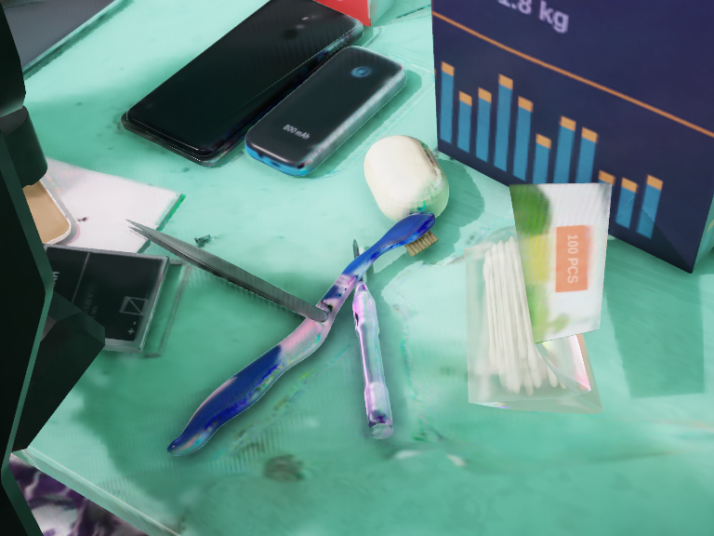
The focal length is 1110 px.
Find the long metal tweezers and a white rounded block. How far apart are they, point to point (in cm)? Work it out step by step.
Long metal tweezers: pixel (266, 291), depth ≈ 57.5 cm
White rounded block: pixel (412, 182), depth ≈ 60.8 cm
Gap in the image plane ≈ 9.7 cm
Depth gap = 60.8 − 57.5 = 3.3 cm
Total distance = √(gap in the image plane² + depth gap²) = √(9.7² + 3.3²) = 10.2 cm
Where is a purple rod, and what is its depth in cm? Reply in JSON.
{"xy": [366, 331], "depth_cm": 55.7}
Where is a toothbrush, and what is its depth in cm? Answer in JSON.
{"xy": [196, 434], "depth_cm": 52.1}
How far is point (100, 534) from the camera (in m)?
0.82
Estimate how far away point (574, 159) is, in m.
0.59
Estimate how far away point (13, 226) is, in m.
0.13
